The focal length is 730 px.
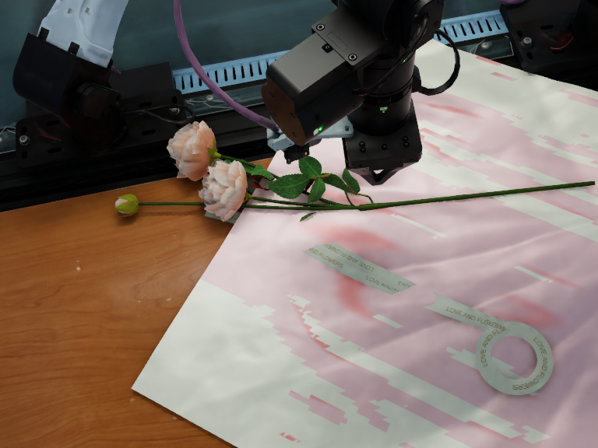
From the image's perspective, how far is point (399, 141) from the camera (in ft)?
2.11

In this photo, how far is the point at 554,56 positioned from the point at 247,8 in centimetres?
39.6

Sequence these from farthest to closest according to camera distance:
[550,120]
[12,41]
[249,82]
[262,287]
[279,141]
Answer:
[12,41] → [249,82] → [550,120] → [262,287] → [279,141]

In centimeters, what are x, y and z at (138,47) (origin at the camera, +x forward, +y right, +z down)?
(95.2, -21.0, -23.0)

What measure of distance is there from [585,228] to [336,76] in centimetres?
39.2

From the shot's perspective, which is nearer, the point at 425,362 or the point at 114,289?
the point at 425,362

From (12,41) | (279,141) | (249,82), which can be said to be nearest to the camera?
(279,141)

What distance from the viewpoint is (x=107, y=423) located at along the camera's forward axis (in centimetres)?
72.3

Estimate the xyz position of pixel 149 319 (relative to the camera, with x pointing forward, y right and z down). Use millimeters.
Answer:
(772, -158, 101)

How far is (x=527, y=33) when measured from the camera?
88.9 cm

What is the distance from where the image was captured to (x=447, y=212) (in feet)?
2.63

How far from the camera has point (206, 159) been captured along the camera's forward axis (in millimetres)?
826

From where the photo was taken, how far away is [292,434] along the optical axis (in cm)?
70.3

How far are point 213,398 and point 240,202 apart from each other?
0.696 feet

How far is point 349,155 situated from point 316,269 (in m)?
0.18

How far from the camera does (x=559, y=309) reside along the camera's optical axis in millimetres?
745

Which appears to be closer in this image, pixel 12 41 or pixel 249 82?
pixel 249 82

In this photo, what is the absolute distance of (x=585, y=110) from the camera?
2.773 feet

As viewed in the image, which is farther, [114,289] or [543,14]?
[543,14]

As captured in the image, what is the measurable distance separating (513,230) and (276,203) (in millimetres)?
261

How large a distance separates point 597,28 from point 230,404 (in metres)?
0.59

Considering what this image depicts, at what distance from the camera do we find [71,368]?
0.75 meters

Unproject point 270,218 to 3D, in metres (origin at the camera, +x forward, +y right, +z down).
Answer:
(0.814, -0.032, -0.006)
